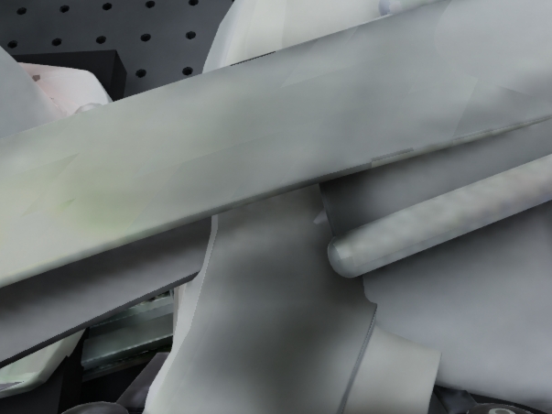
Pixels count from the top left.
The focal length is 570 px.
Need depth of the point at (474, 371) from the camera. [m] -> 0.116 m.
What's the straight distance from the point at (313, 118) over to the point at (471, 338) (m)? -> 0.057 m.
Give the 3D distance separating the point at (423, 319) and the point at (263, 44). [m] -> 0.075 m.
